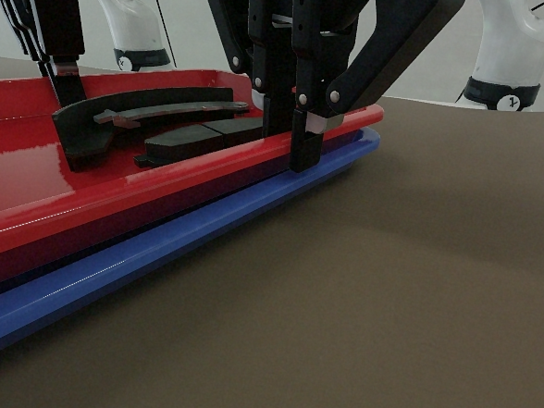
<question>What is the distance between the camera and point (435, 243)? Report lengths in cm.</question>
<answer>About 17 centimetres</answer>
<question>What is the distance between the camera and point (485, 93)? Report lengths in cm.</question>
<answer>About 51 centimetres</answer>
<question>What is the distance between the camera and point (212, 336)? Report lengths in cm.</question>
<answer>About 13 centimetres</answer>
<question>What is the distance between the camera and point (376, 263)? Report lengths in cm.</question>
<answer>About 16 centimetres</answer>
<question>What is the distance between the camera and point (297, 149)? Report lengths in cm.</question>
<answer>About 16 centimetres</answer>
<question>What is the distance between the camera and point (168, 212)? Report lengths in cm.</question>
<answer>About 15 centimetres</answer>
<question>Range to point (469, 293)? Report lengths in cm.</question>
<answer>About 14 centimetres</answer>
<question>Distance from point (376, 263) to point (168, 212)? Report lengths in cm.</question>
<answer>About 11 centimetres</answer>
